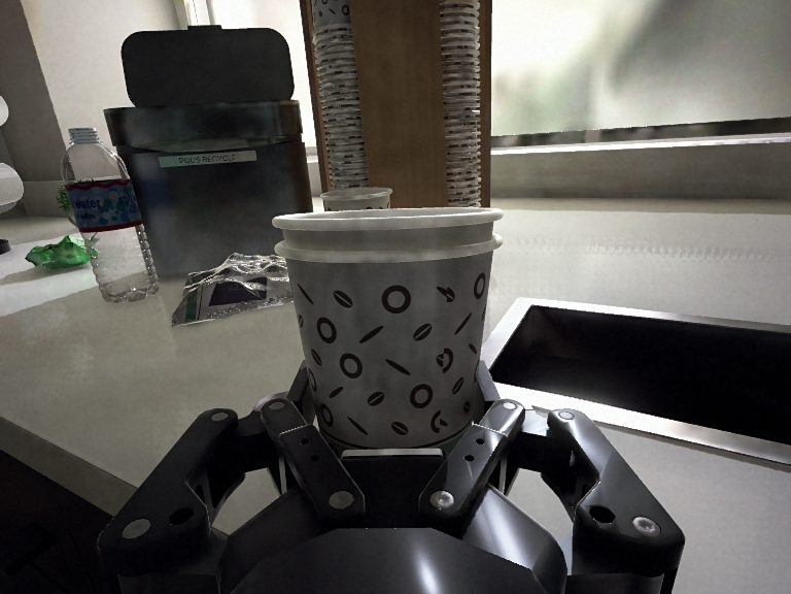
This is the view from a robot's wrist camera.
Judging by the wrist camera, the tool tip reaches alignment with the clear plastic water bottle located at x=96, y=202 by moving up.
Right now, the clear plastic bag located at x=262, y=275 is 34.2 centimeters from the gripper tips.
The clear plastic water bottle located at x=96, y=202 lies to the gripper's left.
